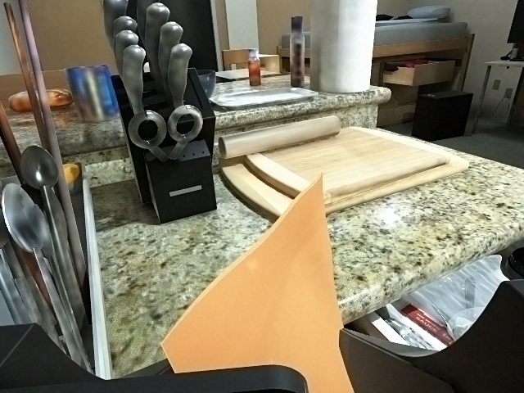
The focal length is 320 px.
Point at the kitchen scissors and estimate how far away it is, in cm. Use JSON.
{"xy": [139, 141], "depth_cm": 41.2}
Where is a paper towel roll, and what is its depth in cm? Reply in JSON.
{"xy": [335, 20], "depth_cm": 76.3}
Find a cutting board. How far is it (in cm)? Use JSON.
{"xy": [354, 160], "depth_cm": 62.4}
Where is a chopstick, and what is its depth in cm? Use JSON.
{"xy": [50, 131], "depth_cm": 27.2}
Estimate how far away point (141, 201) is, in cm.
59.0
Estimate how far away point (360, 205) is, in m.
0.532
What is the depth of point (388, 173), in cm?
55.8
